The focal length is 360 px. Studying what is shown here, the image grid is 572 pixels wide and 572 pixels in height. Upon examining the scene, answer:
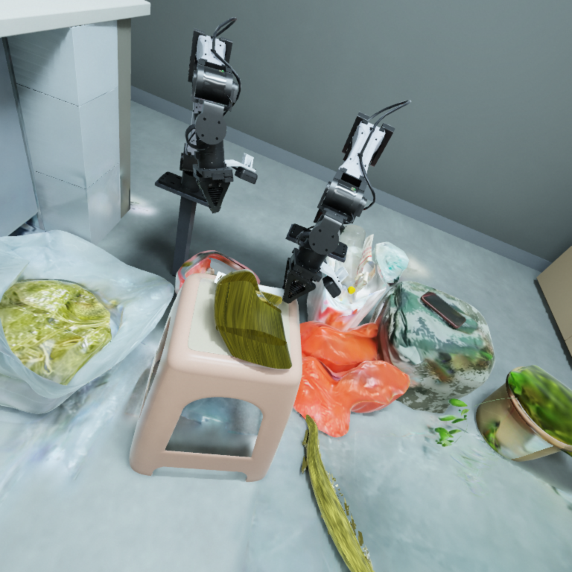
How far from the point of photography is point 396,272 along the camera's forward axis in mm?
1311

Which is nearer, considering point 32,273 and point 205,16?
point 32,273

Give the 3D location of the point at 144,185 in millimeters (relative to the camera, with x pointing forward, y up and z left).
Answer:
(1821, 510, 713)

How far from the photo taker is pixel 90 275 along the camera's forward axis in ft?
4.061

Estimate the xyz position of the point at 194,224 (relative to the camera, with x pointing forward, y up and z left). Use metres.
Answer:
(1.726, 0.294, 0.437)

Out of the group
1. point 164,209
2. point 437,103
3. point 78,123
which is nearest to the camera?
point 78,123

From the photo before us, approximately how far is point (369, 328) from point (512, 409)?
54.8 cm

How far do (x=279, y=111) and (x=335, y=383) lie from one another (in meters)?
1.753

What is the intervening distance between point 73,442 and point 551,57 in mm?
2556

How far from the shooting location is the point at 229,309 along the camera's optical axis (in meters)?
0.693

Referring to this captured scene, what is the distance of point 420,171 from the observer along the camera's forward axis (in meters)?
2.269

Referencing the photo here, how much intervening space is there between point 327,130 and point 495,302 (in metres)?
1.429

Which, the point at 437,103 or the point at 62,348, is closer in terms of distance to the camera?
the point at 62,348

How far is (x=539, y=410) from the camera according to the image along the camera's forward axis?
1188 millimetres

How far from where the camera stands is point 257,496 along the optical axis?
1002mm

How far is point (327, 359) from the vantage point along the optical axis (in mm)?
1244

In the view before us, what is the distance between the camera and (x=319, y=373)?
3.984 ft
